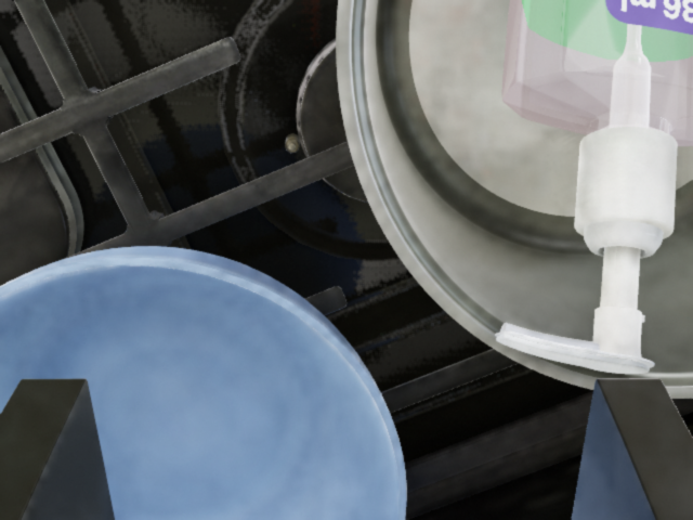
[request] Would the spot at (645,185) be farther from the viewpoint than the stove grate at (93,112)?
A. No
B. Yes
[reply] A. No
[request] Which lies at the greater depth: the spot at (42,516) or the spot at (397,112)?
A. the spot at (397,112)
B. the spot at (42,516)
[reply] A. the spot at (397,112)
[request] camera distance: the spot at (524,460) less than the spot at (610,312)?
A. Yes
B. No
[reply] B. No
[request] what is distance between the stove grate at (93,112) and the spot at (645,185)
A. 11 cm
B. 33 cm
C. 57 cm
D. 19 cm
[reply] D. 19 cm
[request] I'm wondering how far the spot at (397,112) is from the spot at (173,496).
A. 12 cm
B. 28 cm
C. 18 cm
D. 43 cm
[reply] C. 18 cm
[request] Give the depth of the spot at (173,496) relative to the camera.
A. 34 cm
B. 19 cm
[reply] A. 34 cm
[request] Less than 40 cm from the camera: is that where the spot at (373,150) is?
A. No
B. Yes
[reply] B. Yes
